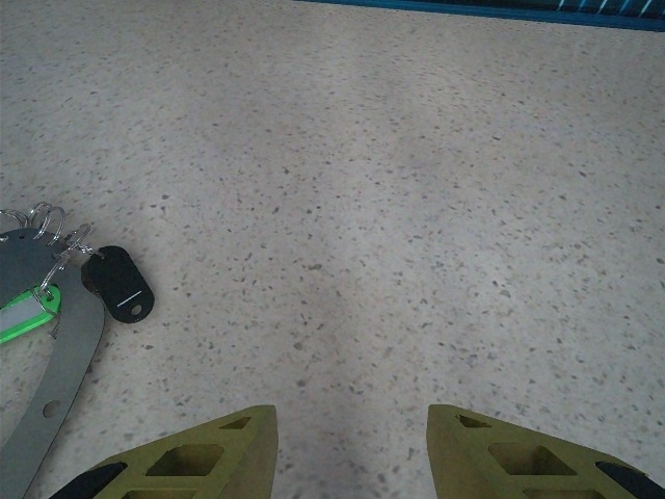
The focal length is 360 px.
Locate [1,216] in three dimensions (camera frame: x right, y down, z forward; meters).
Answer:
(-0.204, -0.020, 0.221)

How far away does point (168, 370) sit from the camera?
171 mm

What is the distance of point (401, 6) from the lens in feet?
1.24

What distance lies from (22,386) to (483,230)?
25.0 centimetres

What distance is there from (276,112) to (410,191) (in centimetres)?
11.9

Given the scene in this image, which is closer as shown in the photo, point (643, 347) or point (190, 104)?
point (643, 347)

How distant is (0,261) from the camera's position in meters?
0.20

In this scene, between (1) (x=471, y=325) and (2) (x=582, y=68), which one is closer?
(1) (x=471, y=325)

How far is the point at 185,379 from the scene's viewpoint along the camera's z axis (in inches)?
6.65

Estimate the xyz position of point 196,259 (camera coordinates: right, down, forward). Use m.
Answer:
(-0.077, 0.006, 0.203)

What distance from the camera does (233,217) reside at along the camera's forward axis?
8.54 inches

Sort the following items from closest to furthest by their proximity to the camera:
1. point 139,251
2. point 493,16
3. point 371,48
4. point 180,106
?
point 139,251 < point 180,106 < point 371,48 < point 493,16

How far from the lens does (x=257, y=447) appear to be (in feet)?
0.24

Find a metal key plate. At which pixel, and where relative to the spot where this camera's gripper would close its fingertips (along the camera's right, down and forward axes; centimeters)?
(83, 338), offset (-12.5, -0.1, 8.3)

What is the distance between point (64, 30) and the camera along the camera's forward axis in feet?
1.08

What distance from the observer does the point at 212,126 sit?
259 millimetres

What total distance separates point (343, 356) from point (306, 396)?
1.00 inches

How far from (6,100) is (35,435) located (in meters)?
0.27
